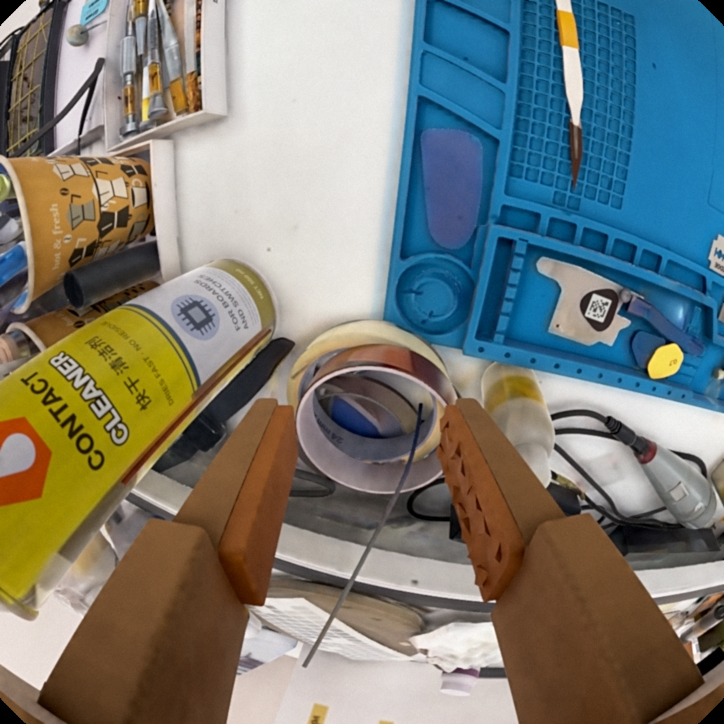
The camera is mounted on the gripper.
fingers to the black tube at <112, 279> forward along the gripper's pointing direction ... 9.9 cm
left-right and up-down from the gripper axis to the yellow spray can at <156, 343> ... left: 8.0 cm and up: 0.1 cm
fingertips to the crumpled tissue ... right: 4.9 cm, down: 17.2 cm and forward: 1.6 cm
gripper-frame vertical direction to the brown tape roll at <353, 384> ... down
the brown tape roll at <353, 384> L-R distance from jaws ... left: 0.5 cm
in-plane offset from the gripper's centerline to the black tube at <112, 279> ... left: 13.6 cm and up: 2.4 cm
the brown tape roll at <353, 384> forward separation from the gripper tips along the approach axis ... 13.2 cm
